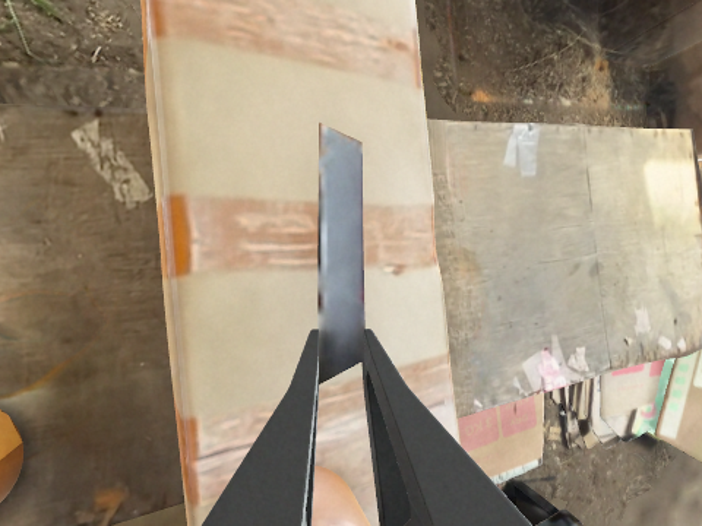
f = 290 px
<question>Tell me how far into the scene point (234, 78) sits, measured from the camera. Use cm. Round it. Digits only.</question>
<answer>16</answer>
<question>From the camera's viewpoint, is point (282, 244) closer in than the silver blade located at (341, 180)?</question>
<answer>No.</answer>
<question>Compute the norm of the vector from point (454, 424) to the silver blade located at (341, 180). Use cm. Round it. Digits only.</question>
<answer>19</answer>
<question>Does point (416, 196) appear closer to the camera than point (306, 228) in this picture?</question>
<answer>No.</answer>
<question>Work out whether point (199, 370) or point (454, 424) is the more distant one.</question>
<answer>point (454, 424)</answer>
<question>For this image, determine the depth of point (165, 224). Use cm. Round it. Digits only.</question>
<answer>14</answer>
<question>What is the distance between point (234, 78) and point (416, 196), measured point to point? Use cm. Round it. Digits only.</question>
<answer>13</answer>
